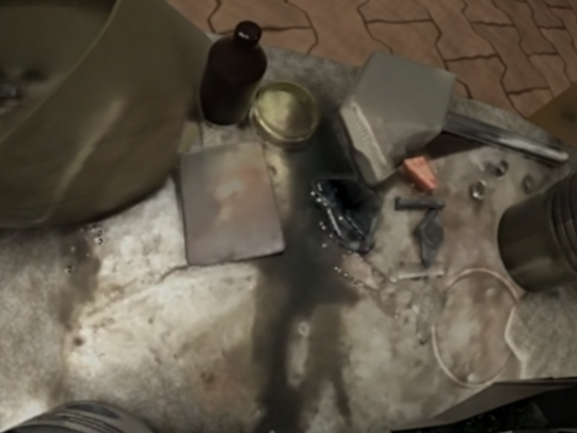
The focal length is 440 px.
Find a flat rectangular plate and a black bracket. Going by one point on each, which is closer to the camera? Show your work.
Flat rectangular plate: at (220, 213), depth ≈ 33.7 cm
Black bracket: at (354, 215), depth ≈ 37.8 cm
Compare the depths: 33.7 < 37.8
Answer: flat rectangular plate
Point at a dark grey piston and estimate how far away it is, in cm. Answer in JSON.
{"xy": [561, 234], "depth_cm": 36.4}
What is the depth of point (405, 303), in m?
0.377
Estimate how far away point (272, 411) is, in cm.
30.0
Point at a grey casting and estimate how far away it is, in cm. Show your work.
Pixel: (404, 115)
Edge pixels: (344, 97), (430, 140)
Span in pixels = √((430 - 344)² + (140 - 97)²) = 96 px
True span ≈ 9.5 cm
Depth = focal length · true span / span in pixels = 440 · 9.5 / 96 = 43.5 cm
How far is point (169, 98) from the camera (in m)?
0.313
